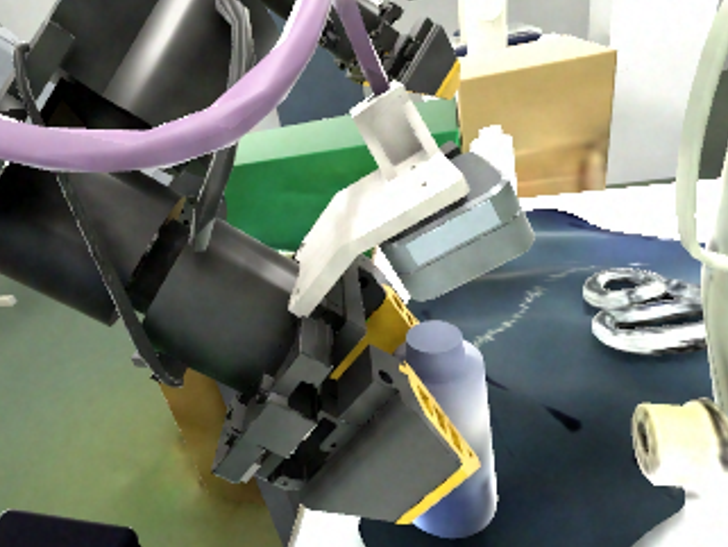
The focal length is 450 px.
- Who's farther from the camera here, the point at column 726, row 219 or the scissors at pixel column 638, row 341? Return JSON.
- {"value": "scissors at pixel column 638, row 341"}
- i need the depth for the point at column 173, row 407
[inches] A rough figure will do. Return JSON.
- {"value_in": 41}
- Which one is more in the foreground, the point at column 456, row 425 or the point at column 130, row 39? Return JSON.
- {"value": "point at column 130, row 39"}
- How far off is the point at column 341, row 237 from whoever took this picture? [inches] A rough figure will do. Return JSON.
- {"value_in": 6}
